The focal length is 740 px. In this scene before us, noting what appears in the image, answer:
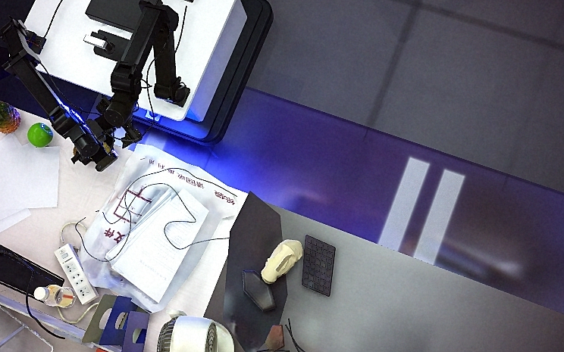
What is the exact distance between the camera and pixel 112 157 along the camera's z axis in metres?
2.285

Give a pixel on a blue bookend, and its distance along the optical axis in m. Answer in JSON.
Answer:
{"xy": [132, 325], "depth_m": 2.158}

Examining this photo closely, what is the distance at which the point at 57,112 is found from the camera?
2172 millimetres

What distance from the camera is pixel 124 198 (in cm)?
237.7

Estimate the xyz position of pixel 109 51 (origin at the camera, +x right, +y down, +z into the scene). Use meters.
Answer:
(-0.590, -0.428, 2.521)

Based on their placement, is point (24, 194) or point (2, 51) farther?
point (2, 51)

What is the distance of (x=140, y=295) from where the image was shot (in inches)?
88.84

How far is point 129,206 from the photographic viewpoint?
2.302 meters

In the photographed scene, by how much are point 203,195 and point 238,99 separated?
2.901 feet

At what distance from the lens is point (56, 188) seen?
8.009ft

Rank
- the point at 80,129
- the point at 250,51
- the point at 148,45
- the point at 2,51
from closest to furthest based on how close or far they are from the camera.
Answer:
the point at 148,45
the point at 80,129
the point at 2,51
the point at 250,51

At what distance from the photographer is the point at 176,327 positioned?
201.6 centimetres

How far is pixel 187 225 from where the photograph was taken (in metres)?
2.284

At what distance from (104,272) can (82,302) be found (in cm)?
12.0

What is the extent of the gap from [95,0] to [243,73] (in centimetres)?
77.7

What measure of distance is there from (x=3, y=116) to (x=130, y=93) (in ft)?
2.034

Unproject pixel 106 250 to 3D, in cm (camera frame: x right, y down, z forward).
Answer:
(-55.6, 23.6, 233.9)

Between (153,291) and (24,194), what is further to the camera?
(24,194)

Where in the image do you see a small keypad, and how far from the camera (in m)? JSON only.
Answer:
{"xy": [318, 258], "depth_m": 2.262}

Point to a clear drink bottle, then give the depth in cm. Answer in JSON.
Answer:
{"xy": [67, 295], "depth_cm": 229.0}
